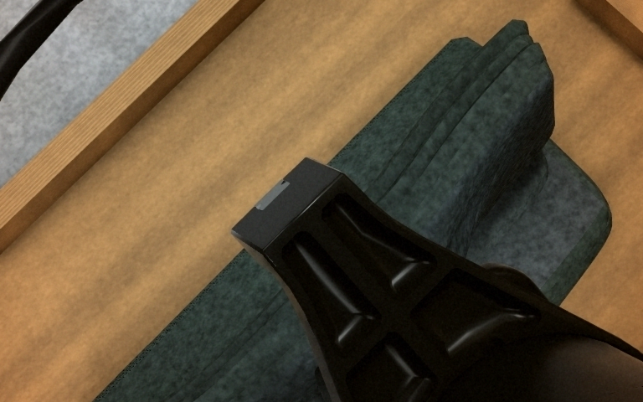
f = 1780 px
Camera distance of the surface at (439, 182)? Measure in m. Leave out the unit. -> 0.415
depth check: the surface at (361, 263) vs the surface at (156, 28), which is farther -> surface at (156, 28)
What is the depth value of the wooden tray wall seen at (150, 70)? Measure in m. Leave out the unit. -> 0.483
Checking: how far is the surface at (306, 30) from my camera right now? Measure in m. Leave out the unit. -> 0.502
